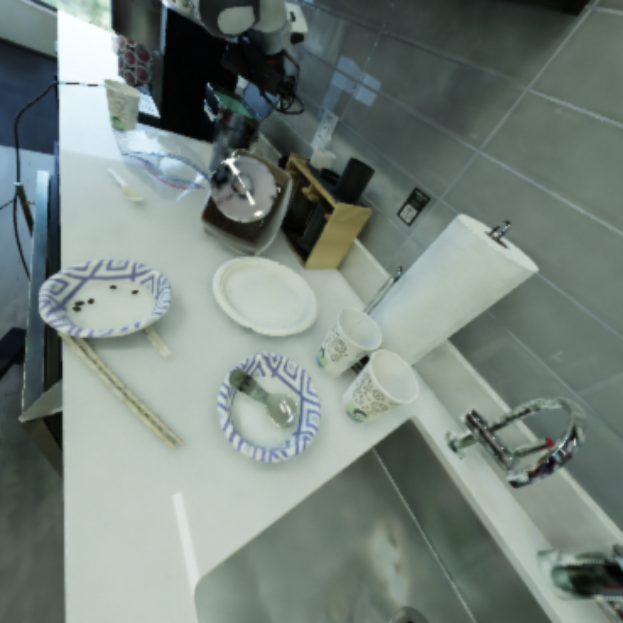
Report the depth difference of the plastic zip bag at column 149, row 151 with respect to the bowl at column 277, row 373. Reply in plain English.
The depth gap between the bowl at column 277, row 373 and the farther plastic zip bag at column 149, row 151 is 0.162 metres.
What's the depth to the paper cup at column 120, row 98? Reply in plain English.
The picture puts the paper cup at column 120, row 98 at a depth of 0.667 metres.
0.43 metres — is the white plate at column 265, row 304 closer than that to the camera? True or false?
false
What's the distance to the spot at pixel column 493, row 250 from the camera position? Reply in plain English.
The distance between the camera and the spot at pixel column 493, row 250 comes out to 0.320 metres.
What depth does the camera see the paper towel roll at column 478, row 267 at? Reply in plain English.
The camera is separated from the paper towel roll at column 478, row 267 by 0.339 metres.
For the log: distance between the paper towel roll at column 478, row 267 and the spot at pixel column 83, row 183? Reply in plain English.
Measured point to point, the paper towel roll at column 478, row 267 and the spot at pixel column 83, row 183 are 0.780 metres apart.
